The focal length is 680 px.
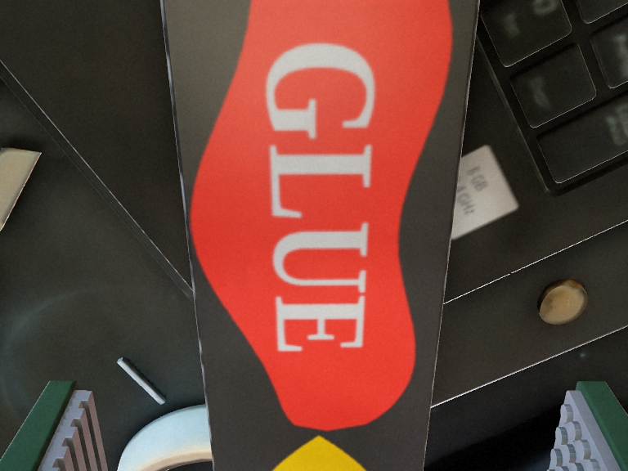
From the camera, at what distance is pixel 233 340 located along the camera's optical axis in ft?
0.483

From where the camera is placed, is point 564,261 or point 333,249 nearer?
point 333,249

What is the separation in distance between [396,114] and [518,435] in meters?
0.178

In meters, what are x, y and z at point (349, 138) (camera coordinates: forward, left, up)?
(0.123, -0.006, 0.018)

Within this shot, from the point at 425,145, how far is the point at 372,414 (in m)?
0.068

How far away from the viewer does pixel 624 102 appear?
0.154 meters

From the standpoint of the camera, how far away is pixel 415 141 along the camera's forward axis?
0.406 feet

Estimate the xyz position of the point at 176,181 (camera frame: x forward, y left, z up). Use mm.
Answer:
(163, 33, 13)

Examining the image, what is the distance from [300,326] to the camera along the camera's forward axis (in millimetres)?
145

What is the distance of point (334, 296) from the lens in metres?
0.141

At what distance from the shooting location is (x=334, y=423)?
0.526ft

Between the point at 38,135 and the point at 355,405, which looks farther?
the point at 38,135

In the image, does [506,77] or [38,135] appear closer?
[506,77]

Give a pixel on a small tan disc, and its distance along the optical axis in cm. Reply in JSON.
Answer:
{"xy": [568, 299], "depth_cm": 19.7}

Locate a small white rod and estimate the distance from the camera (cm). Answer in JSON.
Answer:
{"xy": [138, 379], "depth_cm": 24.2}

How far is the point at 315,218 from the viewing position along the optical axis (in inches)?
5.19

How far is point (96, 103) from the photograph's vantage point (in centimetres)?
15.3

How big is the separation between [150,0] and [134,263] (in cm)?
10.0

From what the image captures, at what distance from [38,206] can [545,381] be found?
7.23 inches
